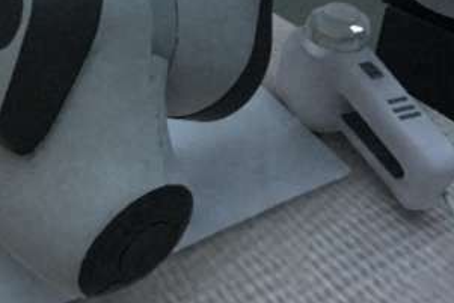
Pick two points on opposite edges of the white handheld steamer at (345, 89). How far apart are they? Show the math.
Actual size ≈ 18.4 cm
Edges: (302, 25), (425, 207)
Size in pixels = √((425 - 302)² + (207 - 25)²) = 220 px
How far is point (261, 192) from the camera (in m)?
0.416
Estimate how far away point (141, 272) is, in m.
0.253
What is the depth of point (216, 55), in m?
0.284
